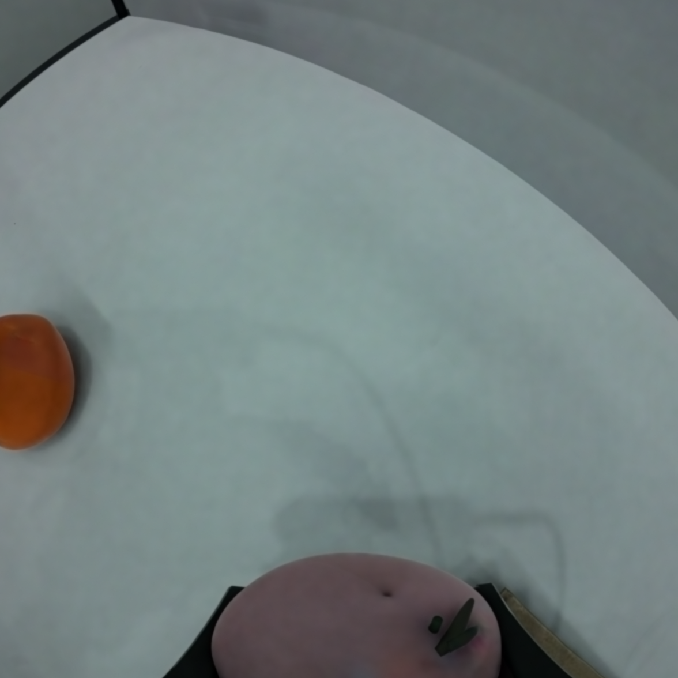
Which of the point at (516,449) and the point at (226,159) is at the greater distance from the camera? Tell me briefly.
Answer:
The point at (226,159) is further.
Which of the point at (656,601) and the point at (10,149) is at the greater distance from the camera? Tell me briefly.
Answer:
The point at (10,149) is further.
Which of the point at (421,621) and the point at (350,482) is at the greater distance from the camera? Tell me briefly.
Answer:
The point at (350,482) is further.
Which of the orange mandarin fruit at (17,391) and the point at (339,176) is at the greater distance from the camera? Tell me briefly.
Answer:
The point at (339,176) is further.
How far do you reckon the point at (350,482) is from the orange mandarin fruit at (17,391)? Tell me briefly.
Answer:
I get 0.177m.
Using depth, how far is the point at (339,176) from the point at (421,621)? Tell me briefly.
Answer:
They're about 0.235m apart.
